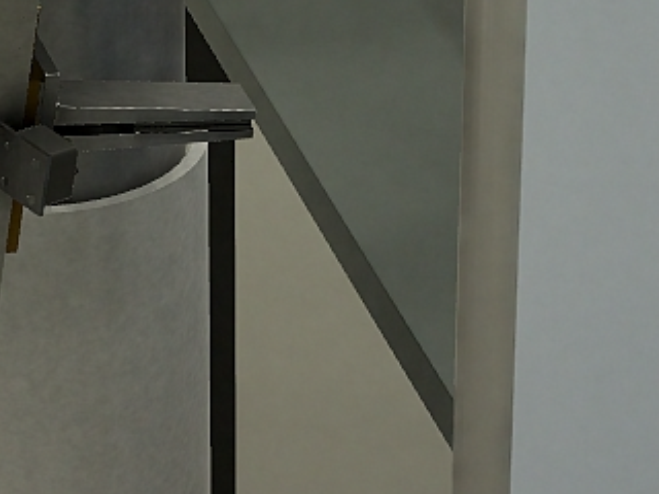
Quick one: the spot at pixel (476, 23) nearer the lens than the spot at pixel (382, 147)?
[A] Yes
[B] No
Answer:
[A]
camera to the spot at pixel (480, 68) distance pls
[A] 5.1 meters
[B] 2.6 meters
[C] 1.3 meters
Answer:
[C]
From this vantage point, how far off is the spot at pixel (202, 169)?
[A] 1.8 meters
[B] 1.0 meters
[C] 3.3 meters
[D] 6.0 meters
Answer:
[A]
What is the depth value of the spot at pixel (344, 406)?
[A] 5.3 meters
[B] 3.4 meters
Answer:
[B]
